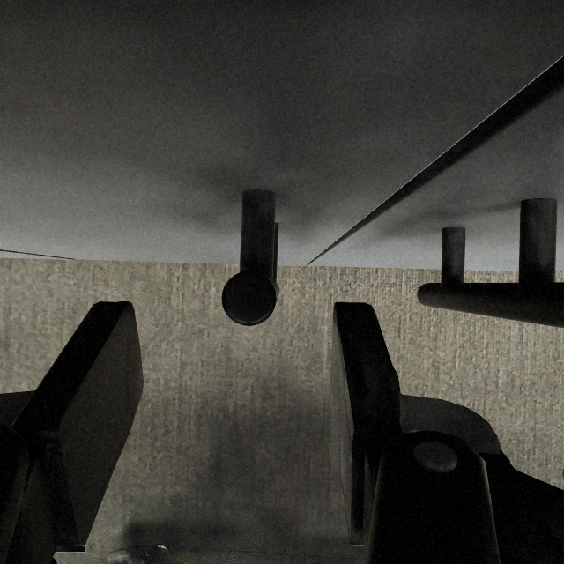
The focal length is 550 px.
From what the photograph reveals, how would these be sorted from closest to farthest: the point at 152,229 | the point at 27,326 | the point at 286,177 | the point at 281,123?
the point at 281,123 → the point at 286,177 → the point at 152,229 → the point at 27,326

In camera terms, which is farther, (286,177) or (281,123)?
(286,177)

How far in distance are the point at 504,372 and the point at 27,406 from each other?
874 mm

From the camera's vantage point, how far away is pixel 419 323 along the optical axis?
849 mm

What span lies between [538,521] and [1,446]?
61mm

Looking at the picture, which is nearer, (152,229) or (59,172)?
(59,172)

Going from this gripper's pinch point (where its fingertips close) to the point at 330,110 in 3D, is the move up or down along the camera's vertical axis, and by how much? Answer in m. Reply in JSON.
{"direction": "up", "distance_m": 0.038}

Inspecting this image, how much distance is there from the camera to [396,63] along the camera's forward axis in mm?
63

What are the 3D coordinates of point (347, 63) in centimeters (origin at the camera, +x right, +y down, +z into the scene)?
(0.8, -2.5, 6.4)

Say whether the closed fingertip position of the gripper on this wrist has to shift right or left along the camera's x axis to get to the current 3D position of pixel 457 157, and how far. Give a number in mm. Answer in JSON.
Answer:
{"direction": "right", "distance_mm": 44}

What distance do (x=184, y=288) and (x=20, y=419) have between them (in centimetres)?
78.7

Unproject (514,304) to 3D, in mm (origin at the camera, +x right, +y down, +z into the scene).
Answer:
(67, 6, 157)

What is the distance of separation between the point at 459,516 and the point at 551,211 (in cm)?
12.2

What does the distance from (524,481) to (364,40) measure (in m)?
0.054

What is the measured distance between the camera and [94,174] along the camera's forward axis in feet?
0.448

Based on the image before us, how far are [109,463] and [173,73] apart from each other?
0.062 m

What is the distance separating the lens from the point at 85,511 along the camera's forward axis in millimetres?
79

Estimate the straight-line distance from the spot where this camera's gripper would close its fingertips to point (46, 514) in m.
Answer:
0.047

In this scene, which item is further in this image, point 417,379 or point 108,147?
point 417,379

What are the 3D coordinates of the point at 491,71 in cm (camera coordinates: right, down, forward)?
(2.5, -2.5, 6.5)

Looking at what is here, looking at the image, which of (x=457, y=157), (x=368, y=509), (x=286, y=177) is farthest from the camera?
(x=286, y=177)

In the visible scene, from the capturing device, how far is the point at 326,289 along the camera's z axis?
2.783 ft

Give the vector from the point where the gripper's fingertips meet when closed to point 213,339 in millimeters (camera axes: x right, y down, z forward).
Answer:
(-97, 77, 740)

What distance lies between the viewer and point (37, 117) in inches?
3.51

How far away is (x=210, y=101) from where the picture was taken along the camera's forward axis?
79mm

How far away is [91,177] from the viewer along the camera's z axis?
0.461 feet

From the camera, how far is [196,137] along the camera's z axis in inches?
3.86
